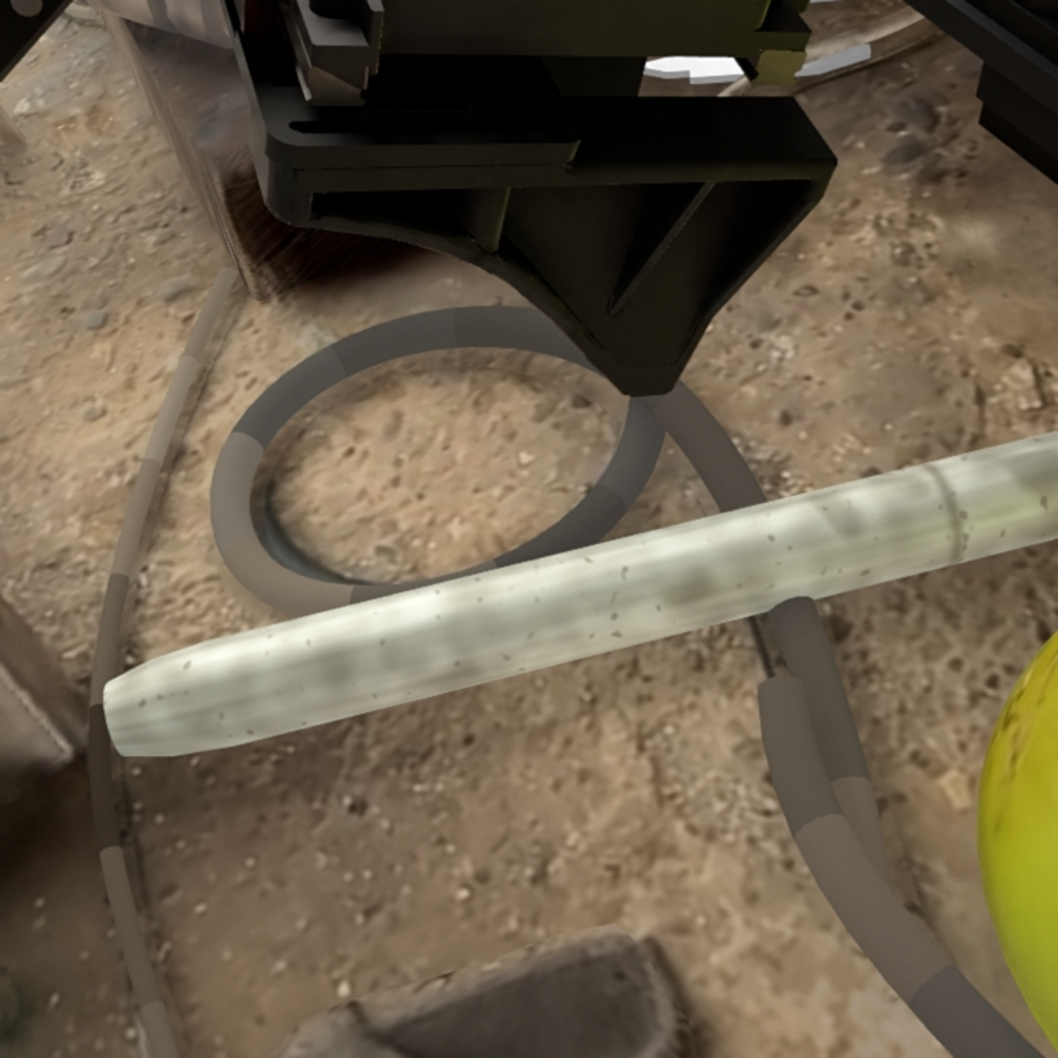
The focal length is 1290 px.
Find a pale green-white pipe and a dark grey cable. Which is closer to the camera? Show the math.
Pale green-white pipe: at (251, 679), depth ≈ 37.6 cm
Dark grey cable: at (470, 328), depth ≈ 46.9 cm
Comparison: 37.6 < 46.9
Closer to the camera: pale green-white pipe
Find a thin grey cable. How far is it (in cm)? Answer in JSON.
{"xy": [141, 966], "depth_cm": 35.6}
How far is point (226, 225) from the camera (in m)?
0.48
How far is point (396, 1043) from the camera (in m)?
0.32
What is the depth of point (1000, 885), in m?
0.29
